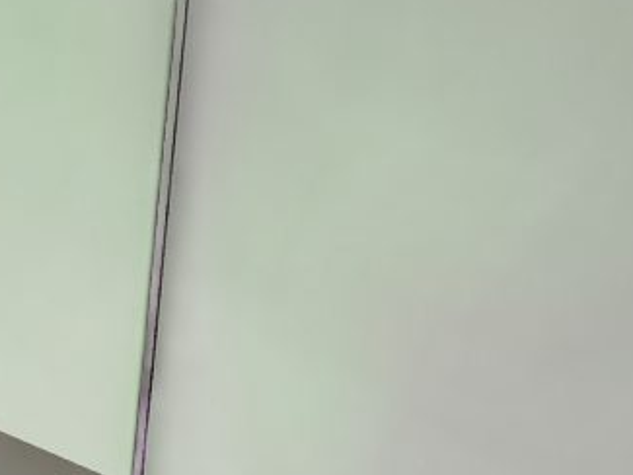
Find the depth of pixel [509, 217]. 15.7 centimeters
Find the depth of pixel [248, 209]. 17.5 centimeters
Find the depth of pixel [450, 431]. 18.1 centimeters
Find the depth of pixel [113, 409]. 21.5 centimeters
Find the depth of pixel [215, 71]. 16.5 centimeters
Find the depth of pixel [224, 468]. 21.1 centimeters
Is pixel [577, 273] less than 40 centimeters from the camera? Yes
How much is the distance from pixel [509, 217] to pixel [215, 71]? 7.3 centimeters
